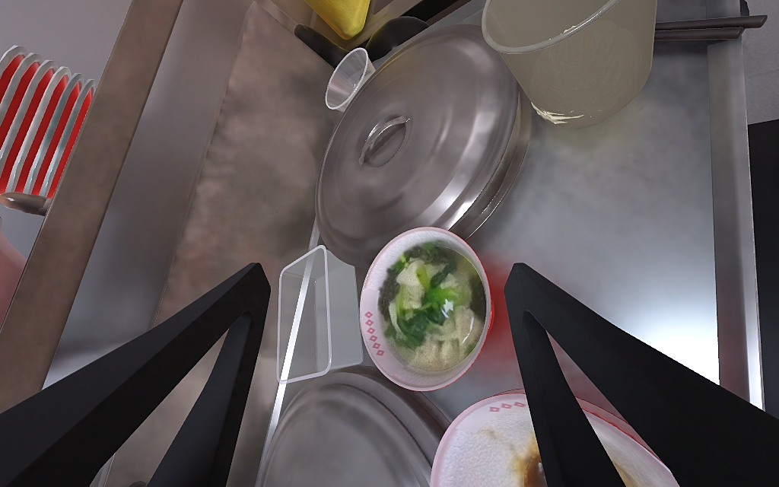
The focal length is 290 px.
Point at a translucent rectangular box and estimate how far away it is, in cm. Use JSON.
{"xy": [330, 337], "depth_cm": 43.9}
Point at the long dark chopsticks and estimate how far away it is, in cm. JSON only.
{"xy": [714, 31], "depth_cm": 27.1}
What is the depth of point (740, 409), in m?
0.043
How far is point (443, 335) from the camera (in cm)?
31.8
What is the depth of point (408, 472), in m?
0.328
